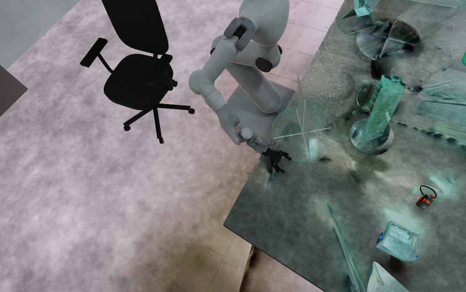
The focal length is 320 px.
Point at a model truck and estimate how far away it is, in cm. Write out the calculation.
Pixel: (397, 244)
Opposite edges: (394, 256), (407, 228)
Apparent size = sqrt((407 - 394)^2 + (256 - 228)^2) = 31 px
Physical size: about 12.8 cm
Depth = focal length * physical size / apparent size = 320 * 12.8 / 31 = 132.1 cm
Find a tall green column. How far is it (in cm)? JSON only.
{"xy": [377, 132], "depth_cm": 155.1}
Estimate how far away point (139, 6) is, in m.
2.13
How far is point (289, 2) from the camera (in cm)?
158.9
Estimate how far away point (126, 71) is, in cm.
254.1
